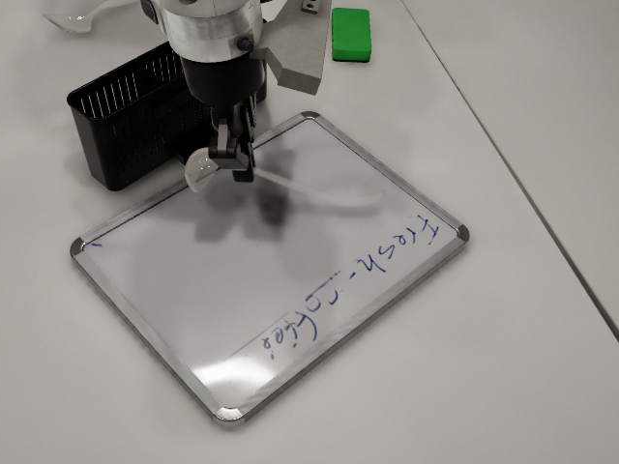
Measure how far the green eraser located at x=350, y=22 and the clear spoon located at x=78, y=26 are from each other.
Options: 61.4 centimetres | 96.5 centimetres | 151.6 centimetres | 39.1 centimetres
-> 39.1 centimetres
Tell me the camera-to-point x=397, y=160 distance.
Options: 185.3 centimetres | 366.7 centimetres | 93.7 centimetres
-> 93.7 centimetres
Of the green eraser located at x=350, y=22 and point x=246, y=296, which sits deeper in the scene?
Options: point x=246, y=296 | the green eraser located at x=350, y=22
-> the green eraser located at x=350, y=22
